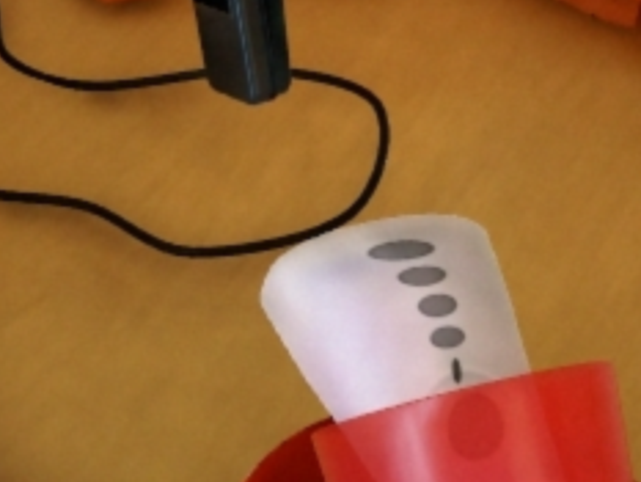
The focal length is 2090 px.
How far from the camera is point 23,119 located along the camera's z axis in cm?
69.8

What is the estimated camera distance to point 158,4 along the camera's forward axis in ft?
2.50

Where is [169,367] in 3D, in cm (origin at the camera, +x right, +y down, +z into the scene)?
(-4.5, 3.7, 61.8)

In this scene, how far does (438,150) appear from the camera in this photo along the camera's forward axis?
72.0 centimetres

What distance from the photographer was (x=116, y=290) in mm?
640

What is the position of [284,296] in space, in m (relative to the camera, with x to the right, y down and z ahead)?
(-0.009, 0.014, 0.520)

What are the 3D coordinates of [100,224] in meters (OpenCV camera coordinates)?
(-0.070, -0.005, 0.663)

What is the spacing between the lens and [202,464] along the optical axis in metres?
0.59

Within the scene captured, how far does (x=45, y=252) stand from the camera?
0.65 metres

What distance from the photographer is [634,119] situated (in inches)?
29.58

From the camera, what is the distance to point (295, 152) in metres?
0.71

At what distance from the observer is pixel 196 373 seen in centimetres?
61.8
